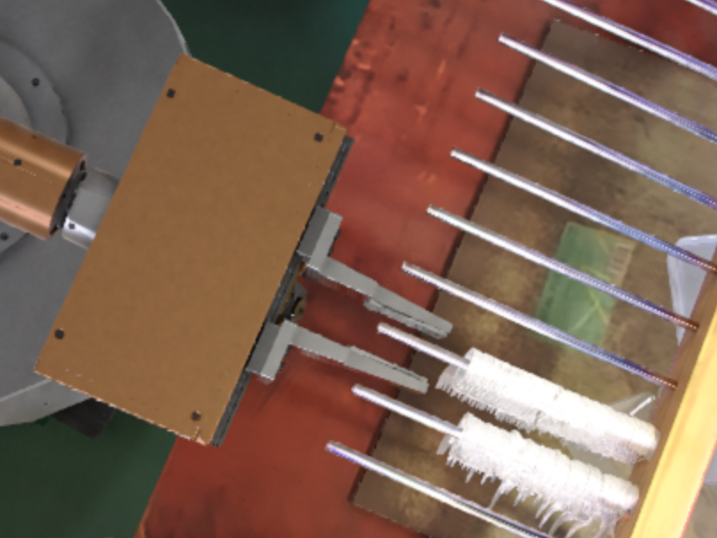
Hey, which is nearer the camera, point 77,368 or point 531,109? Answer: Point 77,368
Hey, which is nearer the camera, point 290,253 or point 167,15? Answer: Point 290,253
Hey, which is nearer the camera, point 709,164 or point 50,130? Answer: Point 709,164
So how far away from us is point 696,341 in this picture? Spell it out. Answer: Sixty centimetres
